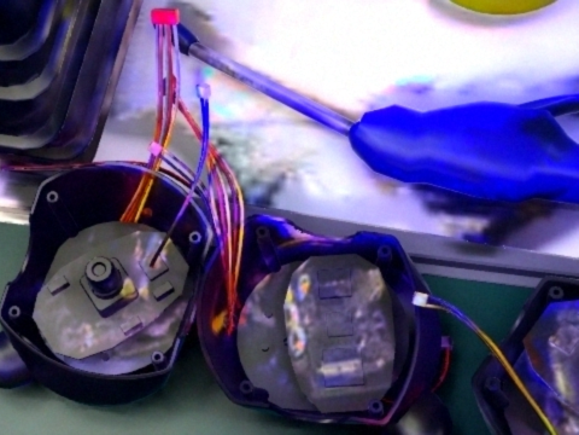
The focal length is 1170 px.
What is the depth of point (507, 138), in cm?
47.3
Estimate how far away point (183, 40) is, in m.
0.526
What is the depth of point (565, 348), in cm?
43.5
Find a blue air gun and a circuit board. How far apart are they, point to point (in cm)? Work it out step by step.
Blue air gun: at (425, 145), depth: about 47.9 cm
Circuit board: at (345, 335), depth: about 45.2 cm
Difference across the image: about 8.3 cm
Depth difference = 47.9 - 45.2 = 2.7 cm
Total distance = sqrt(difference across the image^2 + depth difference^2) = sqrt(8.3^2 + 2.7^2) = 8.7 cm
